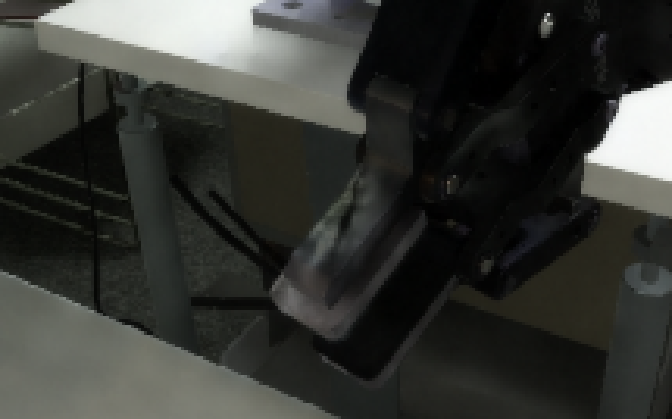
| point (589, 186) z distance from camera | 0.581 m. |
| point (154, 236) vs point (254, 54) farther | Point (154, 236). |
| point (282, 361) range from camera | 1.237 m. |
| real distance point (454, 54) to point (154, 236) | 0.709 m. |
| true distance point (589, 186) to point (432, 404) | 0.573 m. |
| point (282, 361) to point (254, 54) dist | 0.609 m. |
